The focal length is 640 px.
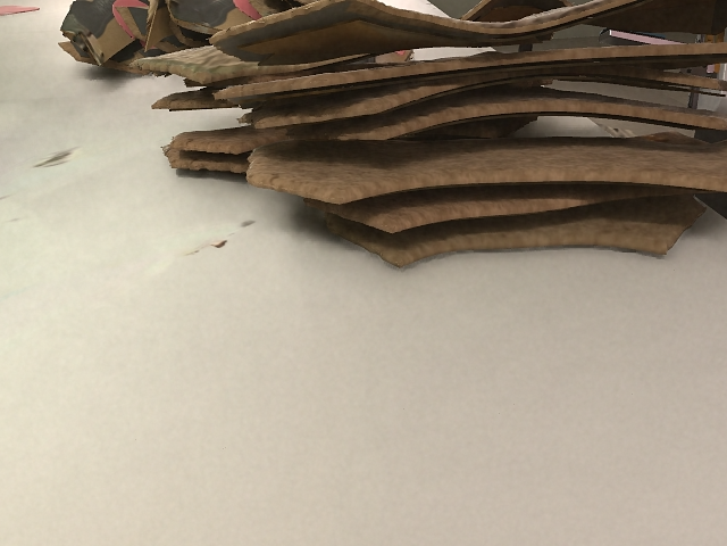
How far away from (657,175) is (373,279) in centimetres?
18.2

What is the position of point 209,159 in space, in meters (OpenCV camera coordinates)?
(-0.128, -0.094, 0.536)

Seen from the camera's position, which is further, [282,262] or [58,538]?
[282,262]

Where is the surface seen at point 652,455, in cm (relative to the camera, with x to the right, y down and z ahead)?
(12.3, 7.7, 27.2)

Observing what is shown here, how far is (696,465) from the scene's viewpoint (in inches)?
10.48

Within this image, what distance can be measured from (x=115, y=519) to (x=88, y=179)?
1.244 feet

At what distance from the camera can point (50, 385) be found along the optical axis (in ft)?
1.06

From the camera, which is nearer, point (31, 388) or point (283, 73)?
point (31, 388)

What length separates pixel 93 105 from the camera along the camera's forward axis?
75.2 cm

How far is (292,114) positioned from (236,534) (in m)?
0.24

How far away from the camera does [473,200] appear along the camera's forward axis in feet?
1.34

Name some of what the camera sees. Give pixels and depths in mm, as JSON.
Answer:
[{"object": "brown irregular sheet", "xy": [326, 82], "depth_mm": 342}]

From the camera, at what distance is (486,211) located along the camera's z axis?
1.322ft

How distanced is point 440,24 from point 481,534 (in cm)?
25.2

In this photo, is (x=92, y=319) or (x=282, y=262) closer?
(x=92, y=319)

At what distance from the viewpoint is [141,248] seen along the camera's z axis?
1.462ft

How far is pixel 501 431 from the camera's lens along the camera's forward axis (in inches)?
11.28

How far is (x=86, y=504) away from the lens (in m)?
0.26
